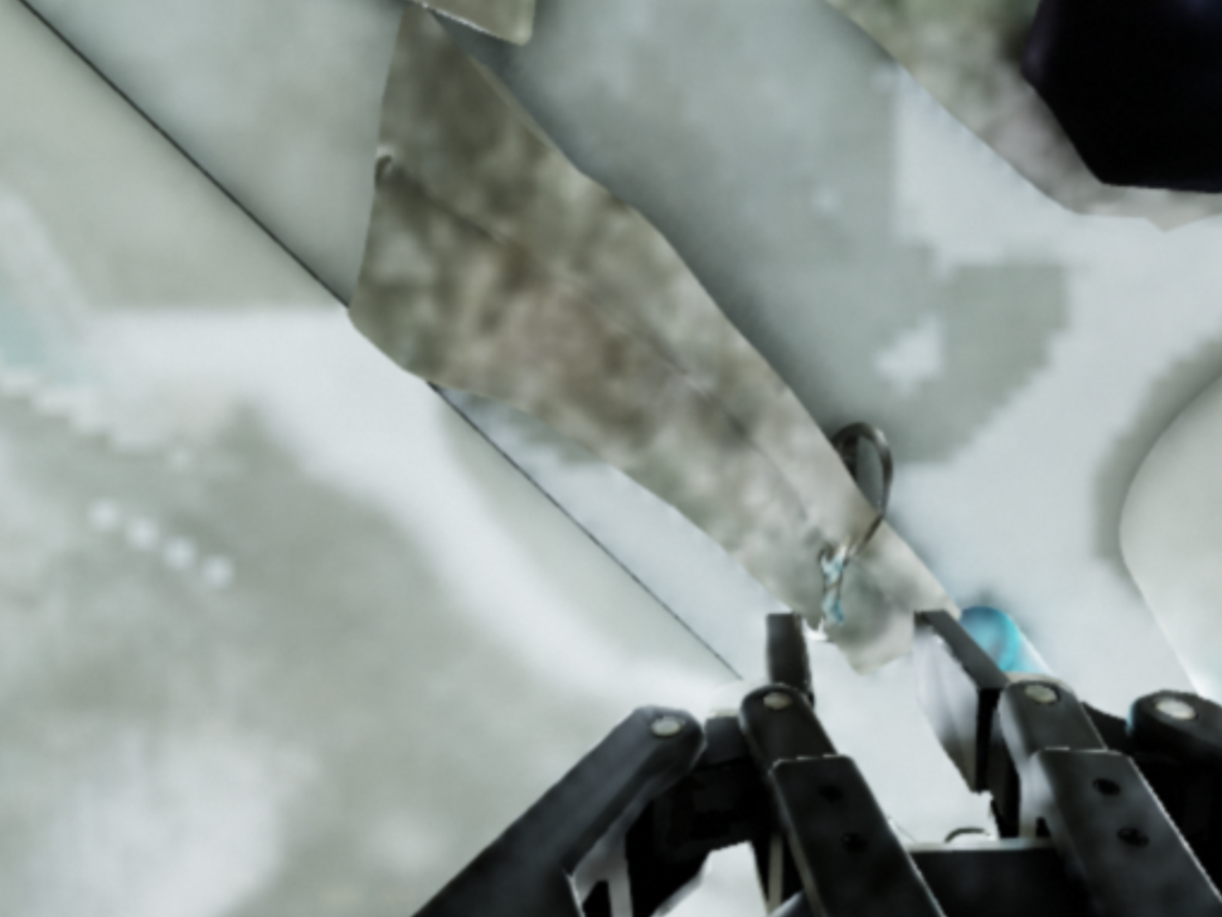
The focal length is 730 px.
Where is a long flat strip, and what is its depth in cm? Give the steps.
Location: (686, 404)
Opposite edges: (377, 154), (823, 586)
Span in the image = √((823 − 377)² + (586 − 154)²) = 621 px
Real span ≈ 13.8 cm
Distance = focal length × real span ÷ span in the image = 730 × 13.8 ÷ 621 = 16.2 cm
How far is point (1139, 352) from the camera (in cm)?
16.6
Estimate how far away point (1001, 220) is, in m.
0.147
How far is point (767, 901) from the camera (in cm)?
11.0
